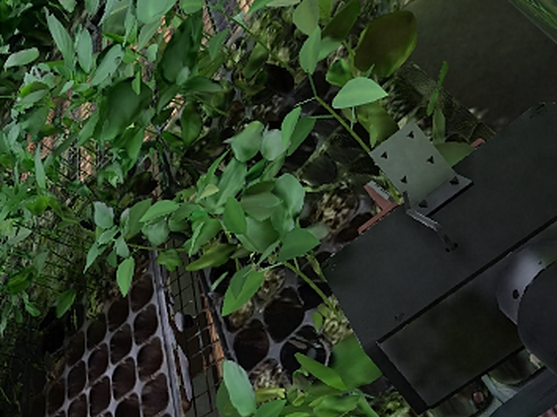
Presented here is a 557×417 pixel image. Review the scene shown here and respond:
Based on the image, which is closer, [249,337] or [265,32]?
[249,337]

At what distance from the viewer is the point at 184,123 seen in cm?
50.2

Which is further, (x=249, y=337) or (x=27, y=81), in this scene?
(x=27, y=81)

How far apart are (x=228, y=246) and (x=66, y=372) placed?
1.146 feet

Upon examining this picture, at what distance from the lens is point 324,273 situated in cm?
27.8

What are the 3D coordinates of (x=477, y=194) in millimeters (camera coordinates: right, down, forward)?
(90, -6, 247)

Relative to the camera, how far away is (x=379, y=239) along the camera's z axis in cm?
26.9

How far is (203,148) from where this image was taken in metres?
0.527

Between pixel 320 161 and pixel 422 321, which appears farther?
pixel 320 161

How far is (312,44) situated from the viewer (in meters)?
0.329

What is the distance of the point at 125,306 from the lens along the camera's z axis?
2.028 ft

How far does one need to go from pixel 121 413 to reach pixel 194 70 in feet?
1.155

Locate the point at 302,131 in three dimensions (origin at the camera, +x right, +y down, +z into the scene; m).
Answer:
(0.015, -0.049, 0.346)

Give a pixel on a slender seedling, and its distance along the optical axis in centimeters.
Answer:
(361, 92), 29.7 centimeters

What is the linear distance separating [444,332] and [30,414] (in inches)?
23.94

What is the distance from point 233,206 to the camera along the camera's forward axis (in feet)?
1.048

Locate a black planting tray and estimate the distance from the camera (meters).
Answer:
(107, 394), 0.578 meters

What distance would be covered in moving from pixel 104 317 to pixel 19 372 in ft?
0.629

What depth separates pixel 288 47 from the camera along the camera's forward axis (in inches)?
22.15
